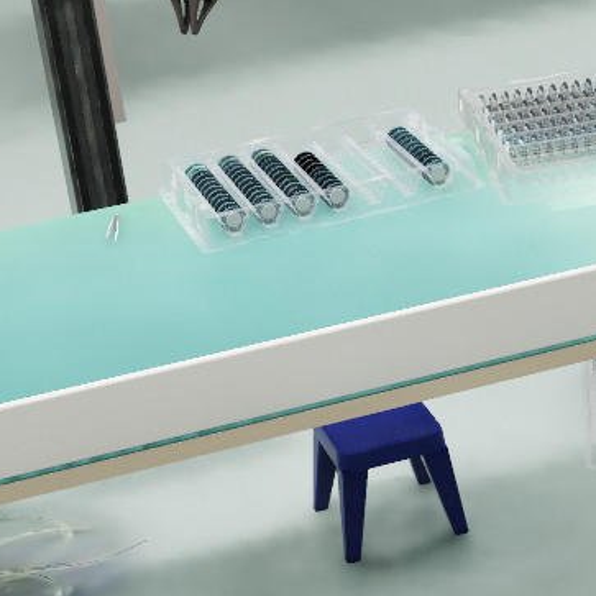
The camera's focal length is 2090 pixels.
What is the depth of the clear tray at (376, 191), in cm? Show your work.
Real size ~ 45.0 cm
Edge pixels: (171, 210), (458, 146)
Apparent size = sqrt((458 - 171)**2 + (210 - 146)**2) = 294 px
Distance = focal length * real size / apparent size = 2090 * 45.0 / 294 = 319.9 cm
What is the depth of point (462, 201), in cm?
312.4
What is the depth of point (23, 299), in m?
2.961
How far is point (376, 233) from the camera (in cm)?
304.5
